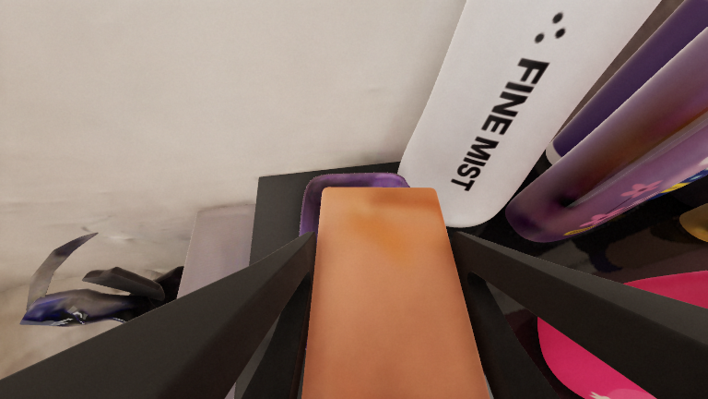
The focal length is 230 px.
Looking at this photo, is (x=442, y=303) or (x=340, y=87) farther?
(x=340, y=87)

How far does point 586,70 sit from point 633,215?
176 mm

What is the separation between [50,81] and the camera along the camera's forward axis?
0.383ft

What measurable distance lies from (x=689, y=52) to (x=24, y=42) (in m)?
0.272

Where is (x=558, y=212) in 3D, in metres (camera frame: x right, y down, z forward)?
(0.123, 0.008, 0.137)

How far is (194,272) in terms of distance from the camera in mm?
189

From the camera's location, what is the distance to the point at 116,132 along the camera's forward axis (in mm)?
144

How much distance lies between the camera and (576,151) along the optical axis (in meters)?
0.125

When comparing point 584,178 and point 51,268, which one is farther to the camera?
point 51,268

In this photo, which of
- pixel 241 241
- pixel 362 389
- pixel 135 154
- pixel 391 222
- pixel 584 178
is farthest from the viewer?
pixel 241 241

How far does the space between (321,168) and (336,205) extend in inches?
4.51

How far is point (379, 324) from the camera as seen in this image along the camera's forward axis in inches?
2.71

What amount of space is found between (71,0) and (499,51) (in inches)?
6.90

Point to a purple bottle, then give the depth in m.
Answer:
[665,124], 0.090 m

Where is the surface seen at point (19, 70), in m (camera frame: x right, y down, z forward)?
(-0.163, -0.063, 0.111)

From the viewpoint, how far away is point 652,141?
95mm

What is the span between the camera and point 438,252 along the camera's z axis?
82 mm

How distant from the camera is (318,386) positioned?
2.38 inches
